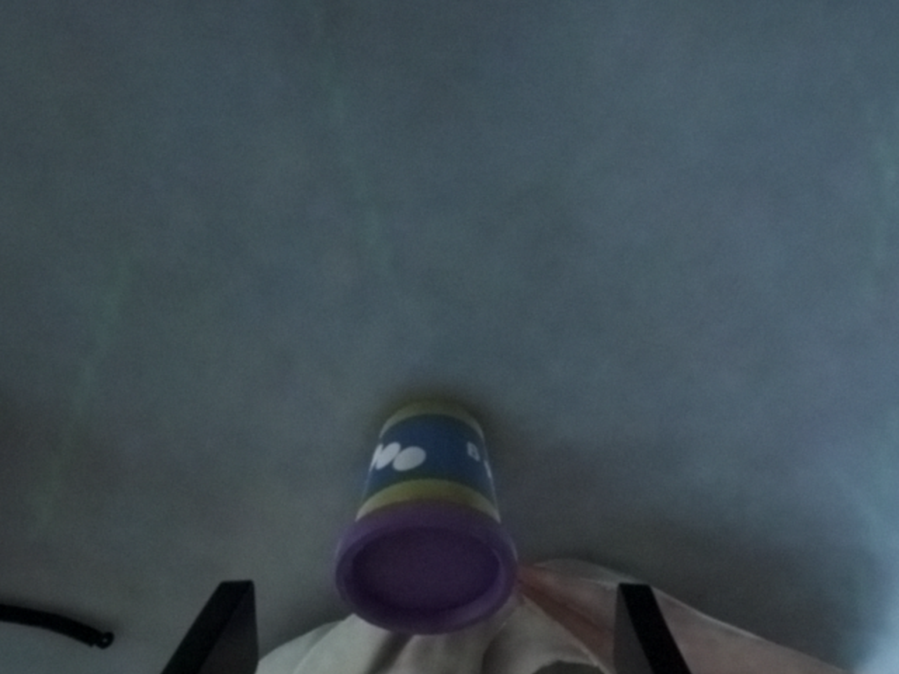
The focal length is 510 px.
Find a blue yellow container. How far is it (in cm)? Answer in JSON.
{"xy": [454, 450], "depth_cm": 15.7}
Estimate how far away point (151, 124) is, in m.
0.136
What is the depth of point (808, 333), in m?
0.169
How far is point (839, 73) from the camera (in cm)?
13.4
